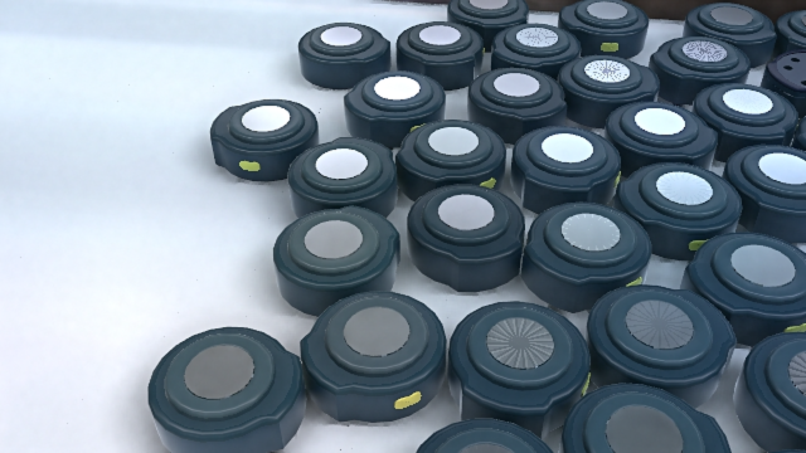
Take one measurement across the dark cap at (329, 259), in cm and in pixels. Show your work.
Actual size: about 3.1 cm
Edge pixels: (275, 278), (399, 235)
Apparent size = sqrt((399 - 275)^2 + (278 - 235)^2) = 131 px
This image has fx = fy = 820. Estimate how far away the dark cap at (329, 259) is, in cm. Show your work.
Depth = focal length * actual size / apparent size = 820 * 3.1 / 131 = 19.4 cm
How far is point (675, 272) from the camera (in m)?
0.203
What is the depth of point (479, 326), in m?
0.173
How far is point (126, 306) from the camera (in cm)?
19.7
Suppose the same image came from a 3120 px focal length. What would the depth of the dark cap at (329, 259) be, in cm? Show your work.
Depth = focal length * actual size / apparent size = 3120 * 3.1 / 131 = 73.8 cm
